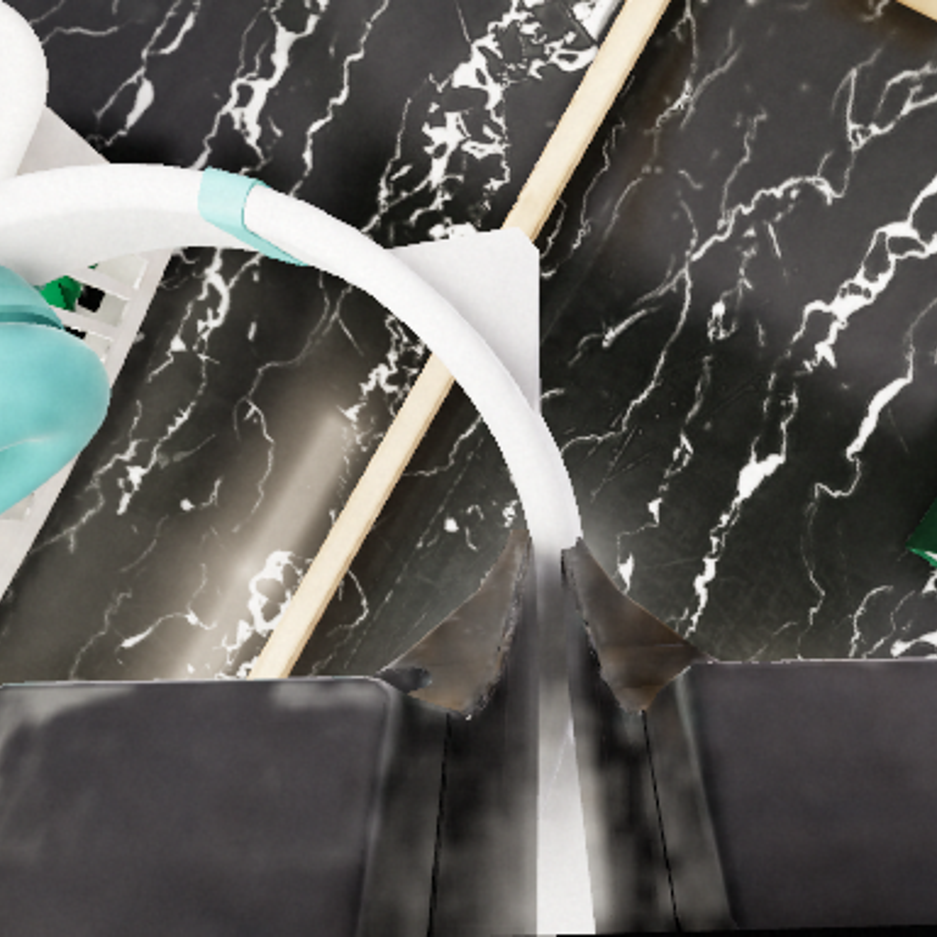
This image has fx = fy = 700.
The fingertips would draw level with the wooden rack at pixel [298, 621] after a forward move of 2.5 inches.
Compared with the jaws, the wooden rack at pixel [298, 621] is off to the left.
